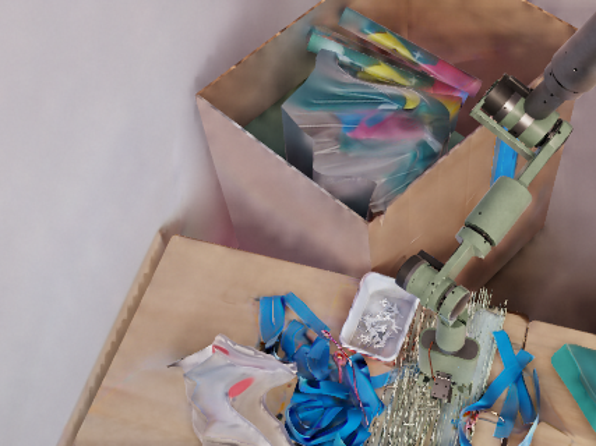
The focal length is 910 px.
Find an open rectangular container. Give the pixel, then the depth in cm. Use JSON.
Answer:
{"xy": [366, 331], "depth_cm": 175.6}

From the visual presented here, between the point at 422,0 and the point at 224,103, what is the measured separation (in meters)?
0.588

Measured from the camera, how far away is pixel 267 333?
70.06 inches

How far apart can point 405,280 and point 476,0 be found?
3.025ft

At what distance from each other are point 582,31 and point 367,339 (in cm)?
75.2

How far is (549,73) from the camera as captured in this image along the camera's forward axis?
1.308 meters

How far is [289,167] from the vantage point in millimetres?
1761

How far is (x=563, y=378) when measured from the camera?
167.7 cm

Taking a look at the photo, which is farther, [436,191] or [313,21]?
[313,21]

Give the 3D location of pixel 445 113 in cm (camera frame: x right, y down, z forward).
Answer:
(30.7, -22.8, 189.3)

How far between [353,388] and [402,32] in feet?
3.344

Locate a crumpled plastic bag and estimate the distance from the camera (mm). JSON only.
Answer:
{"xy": [242, 388], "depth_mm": 1592}

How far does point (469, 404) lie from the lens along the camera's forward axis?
166.2 cm

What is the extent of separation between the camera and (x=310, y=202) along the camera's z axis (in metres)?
1.797

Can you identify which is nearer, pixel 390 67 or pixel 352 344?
pixel 352 344

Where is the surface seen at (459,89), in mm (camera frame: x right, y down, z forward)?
(357, -294, 2009)

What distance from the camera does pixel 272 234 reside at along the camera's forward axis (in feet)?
6.916

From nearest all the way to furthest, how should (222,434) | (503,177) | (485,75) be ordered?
(503,177)
(222,434)
(485,75)

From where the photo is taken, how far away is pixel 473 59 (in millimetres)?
2200
